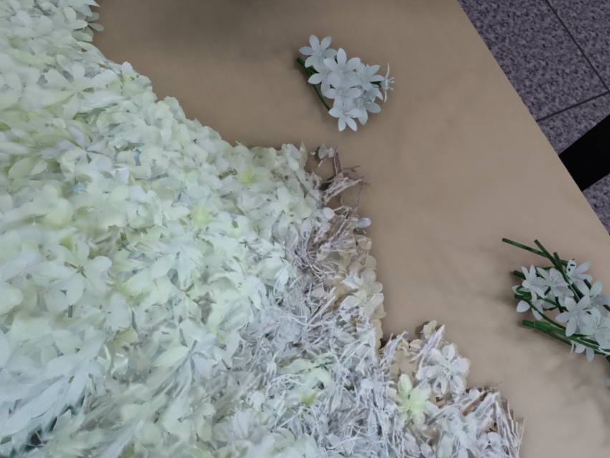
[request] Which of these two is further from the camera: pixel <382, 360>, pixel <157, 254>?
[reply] pixel <382, 360>
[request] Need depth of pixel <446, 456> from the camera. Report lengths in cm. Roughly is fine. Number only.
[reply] 35
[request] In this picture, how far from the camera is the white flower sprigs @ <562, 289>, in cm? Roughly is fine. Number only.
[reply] 37
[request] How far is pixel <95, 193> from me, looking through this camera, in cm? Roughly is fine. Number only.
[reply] 29
